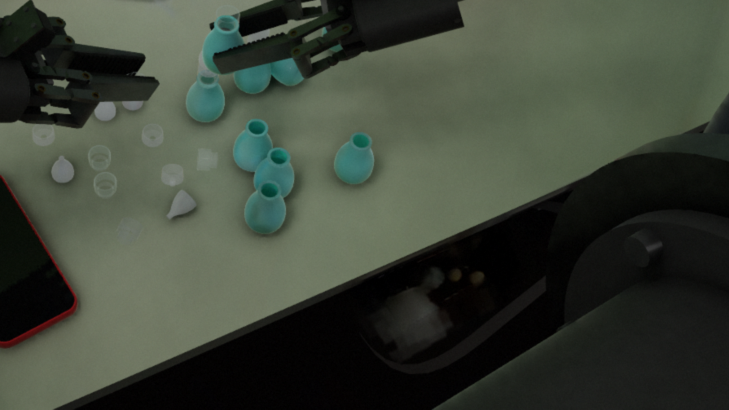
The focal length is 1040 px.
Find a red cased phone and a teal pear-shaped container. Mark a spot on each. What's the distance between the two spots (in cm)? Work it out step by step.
Red cased phone: at (19, 284), depth: about 86.2 cm
Teal pear-shaped container: at (267, 207), depth: about 90.4 cm
Difference across the image: about 21.3 cm
Depth difference = 90.4 - 86.2 = 4.2 cm
Total distance = sqrt(difference across the image^2 + depth difference^2) = sqrt(21.3^2 + 4.2^2) = 21.7 cm
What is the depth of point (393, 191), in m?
0.981
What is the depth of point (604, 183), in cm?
33.3
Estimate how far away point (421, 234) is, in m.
0.957
